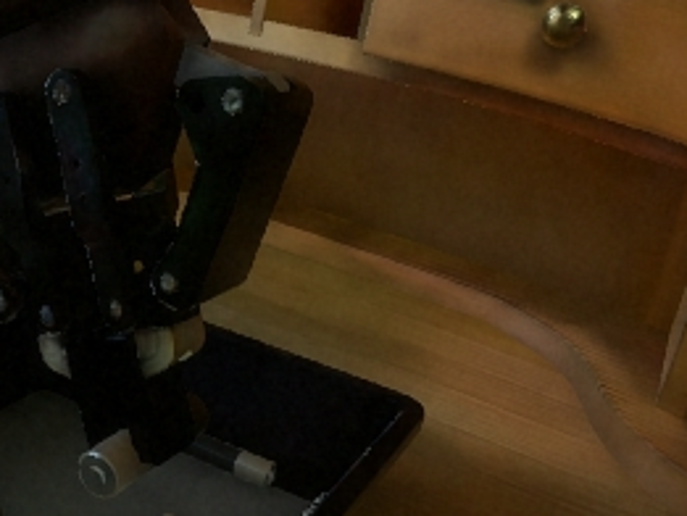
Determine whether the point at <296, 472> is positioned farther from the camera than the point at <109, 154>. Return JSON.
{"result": true}
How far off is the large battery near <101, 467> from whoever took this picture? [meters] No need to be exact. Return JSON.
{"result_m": 0.22}
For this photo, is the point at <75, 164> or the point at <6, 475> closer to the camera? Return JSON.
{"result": "point at <75, 164>"}
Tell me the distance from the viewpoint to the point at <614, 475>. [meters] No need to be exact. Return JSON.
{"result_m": 0.39}
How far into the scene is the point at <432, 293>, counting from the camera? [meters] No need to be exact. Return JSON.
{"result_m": 0.58}
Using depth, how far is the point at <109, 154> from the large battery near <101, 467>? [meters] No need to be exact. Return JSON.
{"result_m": 0.08}
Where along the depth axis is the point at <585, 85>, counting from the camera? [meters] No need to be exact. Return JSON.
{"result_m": 0.41}
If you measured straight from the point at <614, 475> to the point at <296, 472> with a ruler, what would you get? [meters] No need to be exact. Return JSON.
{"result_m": 0.17}
